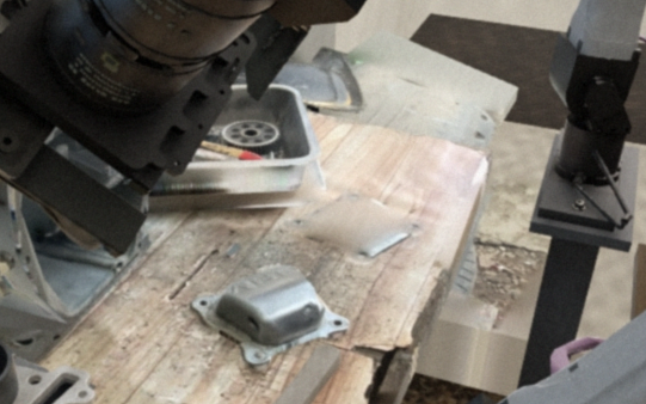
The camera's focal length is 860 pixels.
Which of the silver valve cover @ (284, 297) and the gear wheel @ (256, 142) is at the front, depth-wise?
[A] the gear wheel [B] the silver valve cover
B
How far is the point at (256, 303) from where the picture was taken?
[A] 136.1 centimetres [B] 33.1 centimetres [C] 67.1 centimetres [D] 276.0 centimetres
C
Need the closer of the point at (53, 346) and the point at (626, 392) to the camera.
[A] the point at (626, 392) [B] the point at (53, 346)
A
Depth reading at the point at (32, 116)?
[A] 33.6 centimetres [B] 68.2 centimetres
A
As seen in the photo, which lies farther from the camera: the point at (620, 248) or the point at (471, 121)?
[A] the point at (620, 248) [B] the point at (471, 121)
B
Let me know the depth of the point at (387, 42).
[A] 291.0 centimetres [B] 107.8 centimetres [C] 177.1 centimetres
C
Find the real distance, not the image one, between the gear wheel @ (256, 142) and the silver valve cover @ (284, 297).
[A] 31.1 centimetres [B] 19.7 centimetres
A
